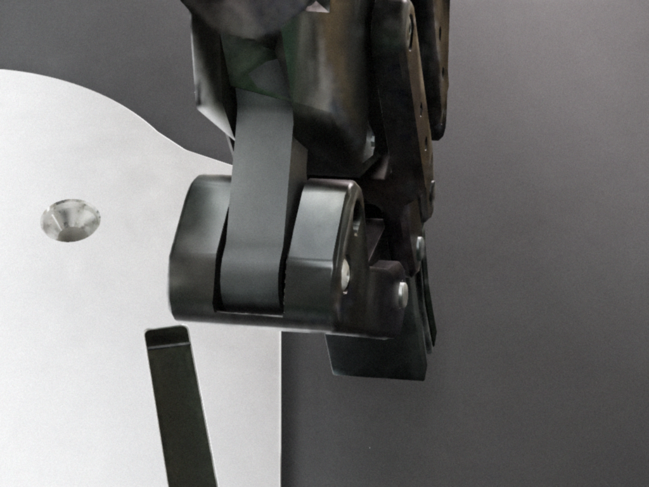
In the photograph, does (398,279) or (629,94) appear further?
(629,94)

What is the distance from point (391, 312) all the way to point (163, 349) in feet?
0.379

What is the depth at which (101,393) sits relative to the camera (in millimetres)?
320

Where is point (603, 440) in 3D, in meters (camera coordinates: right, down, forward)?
(0.075, 0.053, 0.346)

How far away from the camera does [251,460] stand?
0.310 m

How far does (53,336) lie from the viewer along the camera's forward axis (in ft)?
1.086

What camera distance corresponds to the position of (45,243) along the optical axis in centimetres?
35.2

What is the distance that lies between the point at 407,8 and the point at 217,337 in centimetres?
14.8

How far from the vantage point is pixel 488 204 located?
15.91 inches

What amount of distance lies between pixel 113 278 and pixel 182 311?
156 millimetres

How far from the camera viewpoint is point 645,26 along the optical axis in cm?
47.2

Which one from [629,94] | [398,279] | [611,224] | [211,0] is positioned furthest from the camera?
[629,94]

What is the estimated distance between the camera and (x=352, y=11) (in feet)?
0.651

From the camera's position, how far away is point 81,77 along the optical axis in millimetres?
432

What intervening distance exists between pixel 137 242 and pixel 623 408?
142 mm

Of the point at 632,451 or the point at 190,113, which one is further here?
the point at 190,113

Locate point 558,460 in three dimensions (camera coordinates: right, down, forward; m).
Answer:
(0.062, 0.058, 0.341)

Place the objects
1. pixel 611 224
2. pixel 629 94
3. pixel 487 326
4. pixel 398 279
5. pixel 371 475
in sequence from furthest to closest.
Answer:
pixel 629 94, pixel 611 224, pixel 487 326, pixel 371 475, pixel 398 279

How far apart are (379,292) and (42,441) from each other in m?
0.126

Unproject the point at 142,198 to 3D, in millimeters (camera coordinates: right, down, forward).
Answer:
(-52, -13, 367)

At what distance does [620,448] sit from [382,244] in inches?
5.11

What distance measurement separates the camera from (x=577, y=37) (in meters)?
0.465

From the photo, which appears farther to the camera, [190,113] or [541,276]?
[190,113]
